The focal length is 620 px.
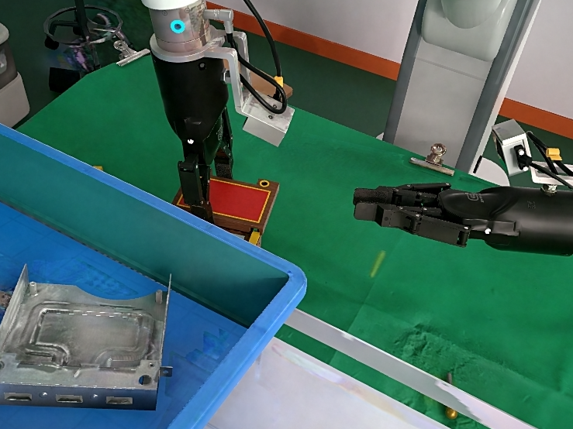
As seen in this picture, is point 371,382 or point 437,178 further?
point 437,178

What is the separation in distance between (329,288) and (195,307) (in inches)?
15.22

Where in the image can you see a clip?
[437,160]

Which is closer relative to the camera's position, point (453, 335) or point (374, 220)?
point (374, 220)

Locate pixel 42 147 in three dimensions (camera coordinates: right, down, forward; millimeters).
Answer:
(-211, -58, 537)

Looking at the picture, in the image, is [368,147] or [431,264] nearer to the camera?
[431,264]

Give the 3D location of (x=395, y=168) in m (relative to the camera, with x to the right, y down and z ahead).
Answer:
(0.185, -0.078, 1.053)

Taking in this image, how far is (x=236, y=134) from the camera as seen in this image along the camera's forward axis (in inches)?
42.92

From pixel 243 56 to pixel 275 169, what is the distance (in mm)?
384

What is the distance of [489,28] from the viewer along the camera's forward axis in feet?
3.904

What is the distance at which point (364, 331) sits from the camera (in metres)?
0.821

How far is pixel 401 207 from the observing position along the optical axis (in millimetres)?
679

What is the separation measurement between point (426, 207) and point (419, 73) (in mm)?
711

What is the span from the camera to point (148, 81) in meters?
1.184

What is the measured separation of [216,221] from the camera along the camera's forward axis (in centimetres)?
79.4

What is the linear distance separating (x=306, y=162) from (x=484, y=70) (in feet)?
1.591

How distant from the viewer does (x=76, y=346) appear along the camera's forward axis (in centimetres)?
45.4

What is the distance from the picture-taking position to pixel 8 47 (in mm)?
2265
